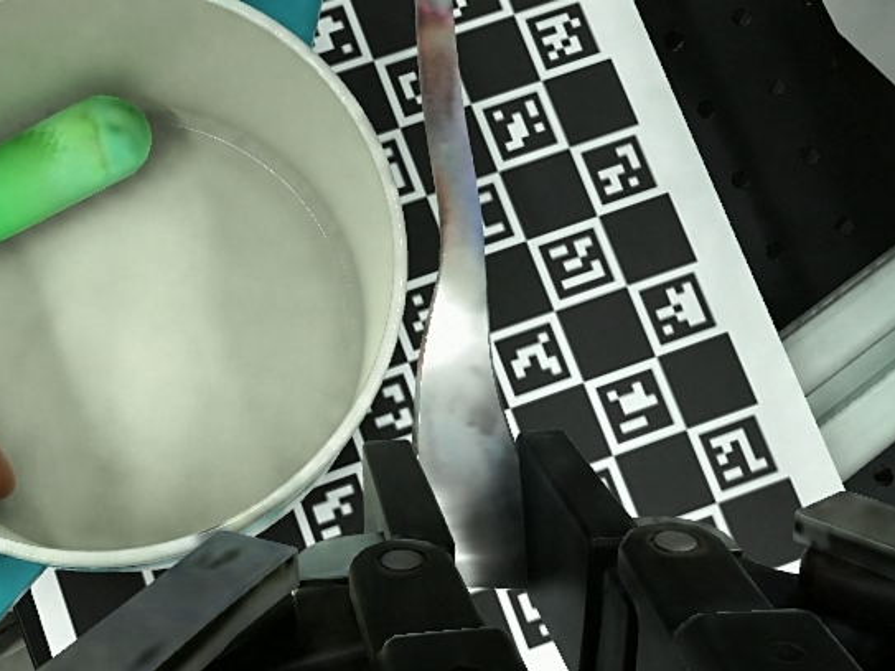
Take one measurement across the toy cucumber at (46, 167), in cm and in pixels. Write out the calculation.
True size ≈ 2.1 cm
Opposite edges: (27, 128), (67, 207)
Apparent size = √((67 - 27)² + (207 - 128)²) = 89 px
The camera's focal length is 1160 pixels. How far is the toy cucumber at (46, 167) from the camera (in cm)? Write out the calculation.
Distance = focal length · true size / apparent size = 1160 · 2.1 / 89 = 27.4 cm
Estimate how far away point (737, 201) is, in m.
0.364
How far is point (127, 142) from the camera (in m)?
0.280
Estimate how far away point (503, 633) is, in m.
0.105
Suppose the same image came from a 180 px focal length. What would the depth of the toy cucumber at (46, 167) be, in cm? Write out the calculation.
Distance = focal length · true size / apparent size = 180 · 2.1 / 89 = 4.2 cm
